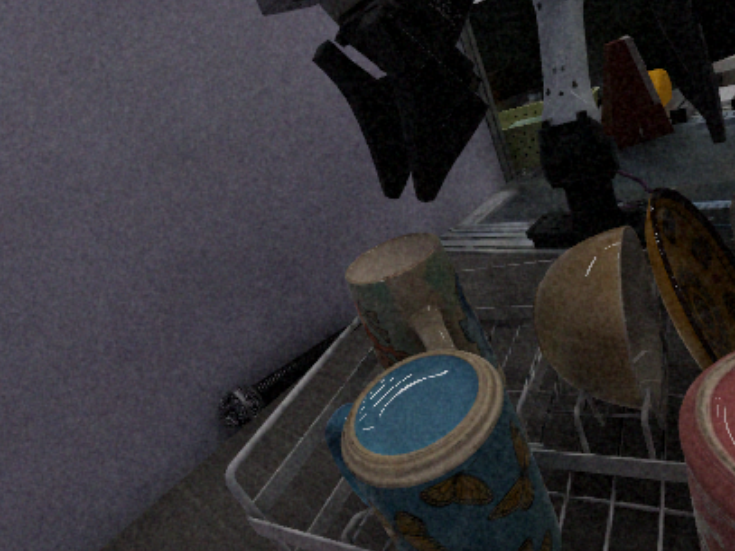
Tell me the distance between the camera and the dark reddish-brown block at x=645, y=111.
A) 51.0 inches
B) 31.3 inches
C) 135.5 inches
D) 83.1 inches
B) 31.3 inches
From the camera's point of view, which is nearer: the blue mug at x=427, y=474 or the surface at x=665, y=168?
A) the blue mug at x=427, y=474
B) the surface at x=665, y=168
A) the blue mug at x=427, y=474
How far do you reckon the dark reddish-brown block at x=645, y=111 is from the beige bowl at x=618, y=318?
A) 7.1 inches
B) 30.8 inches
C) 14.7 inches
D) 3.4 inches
B) 30.8 inches
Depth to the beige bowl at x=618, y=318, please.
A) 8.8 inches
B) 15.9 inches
A) 8.8 inches
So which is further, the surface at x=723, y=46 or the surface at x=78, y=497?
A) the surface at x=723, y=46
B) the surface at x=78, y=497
B) the surface at x=78, y=497
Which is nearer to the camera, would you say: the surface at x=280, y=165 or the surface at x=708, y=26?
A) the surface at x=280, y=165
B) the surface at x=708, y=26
B) the surface at x=708, y=26
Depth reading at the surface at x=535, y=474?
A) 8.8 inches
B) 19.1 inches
A) 8.8 inches
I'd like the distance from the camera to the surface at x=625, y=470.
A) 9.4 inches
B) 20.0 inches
A) 9.4 inches
